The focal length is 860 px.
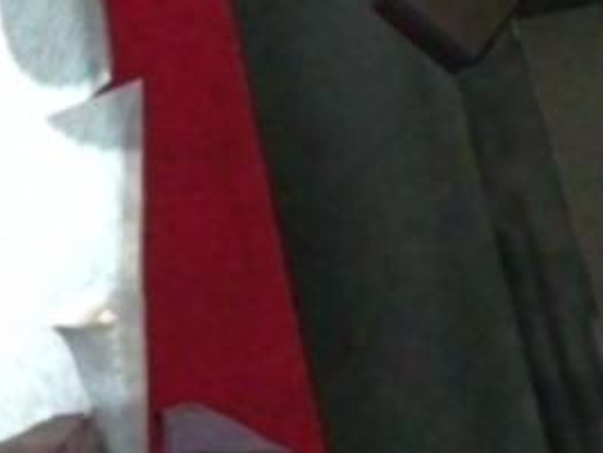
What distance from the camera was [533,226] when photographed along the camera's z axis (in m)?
0.334

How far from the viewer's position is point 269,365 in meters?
0.236

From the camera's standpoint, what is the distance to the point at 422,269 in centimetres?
32.9

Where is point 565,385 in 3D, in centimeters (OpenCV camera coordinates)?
(9.0, 5.6, 31.6)

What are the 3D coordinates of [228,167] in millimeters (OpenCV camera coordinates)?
(-22, -17, 255)

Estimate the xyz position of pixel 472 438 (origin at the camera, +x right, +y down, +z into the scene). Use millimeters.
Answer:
(58, 74, 310)

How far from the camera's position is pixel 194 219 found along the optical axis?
0.250 metres

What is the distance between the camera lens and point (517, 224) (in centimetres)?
33.5

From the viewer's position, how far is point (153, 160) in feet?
0.840

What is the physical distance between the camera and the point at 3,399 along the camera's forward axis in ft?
0.483

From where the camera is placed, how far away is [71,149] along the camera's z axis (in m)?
0.133

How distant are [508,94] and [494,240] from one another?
5.9 cm

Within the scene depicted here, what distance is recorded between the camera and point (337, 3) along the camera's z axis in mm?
365
